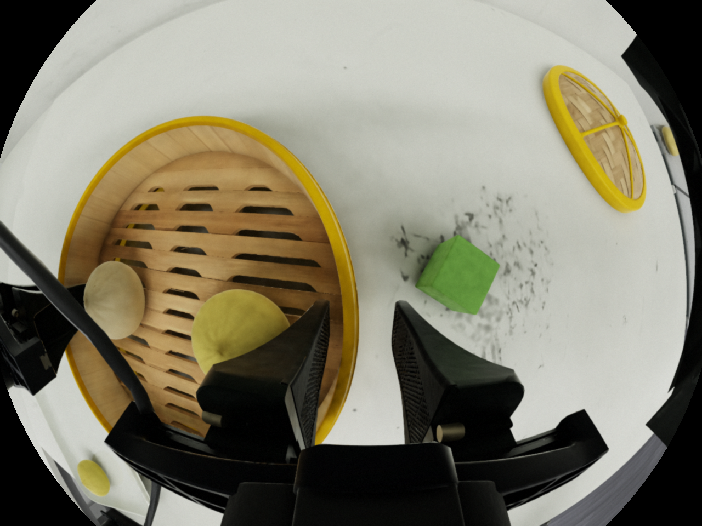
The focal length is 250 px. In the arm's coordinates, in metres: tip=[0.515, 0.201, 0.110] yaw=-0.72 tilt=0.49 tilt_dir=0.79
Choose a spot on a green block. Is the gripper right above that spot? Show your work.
Green block: at (459, 264)
Going straight down, the gripper lands at: (358, 309)
Offset right in the image ≈ 0.053 m
Offset up in the image ≈ 0.026 m
Image right, in the arm's axes = (cos(yaw), sin(yaw)) = (cos(-0.72), sin(-0.72)) = (0.752, -0.659)
Image up, in the arm's axes = (-sin(yaw), cos(yaw)) = (0.659, 0.752)
Move = offset right × image right + offset up × image up = 0.053 × (0.752, -0.659) + 0.026 × (0.659, 0.752) = (0.057, -0.015) m
New position = tip + move = (0.515, 0.201) + (0.057, -0.015) = (0.572, 0.186) m
Distance to move = √(0.057² + (-0.015)²) = 0.059 m
Lined up (within 0.02 m)? 0.059 ≥ 0.02, so no
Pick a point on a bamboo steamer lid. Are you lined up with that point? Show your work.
Bamboo steamer lid: at (617, 166)
Going straight down, the gripper lands at: (358, 309)
Offset right in the image ≈ 0.291 m
Offset up in the image ≈ 0.145 m
Image right, in the arm's axes = (cos(yaw), sin(yaw)) = (cos(-0.72), sin(-0.72)) = (0.752, -0.659)
Image up, in the arm's axes = (-sin(yaw), cos(yaw)) = (0.659, 0.752)
Move = offset right × image right + offset up × image up = 0.291 × (0.752, -0.659) + 0.145 × (0.659, 0.752) = (0.314, -0.083) m
New position = tip + move = (0.515, 0.201) + (0.314, -0.083) = (0.829, 0.118) m
Distance to move = √(0.314² + (-0.083)²) = 0.325 m
Lined up (within 0.02 m)? 0.325 ≥ 0.02, so no
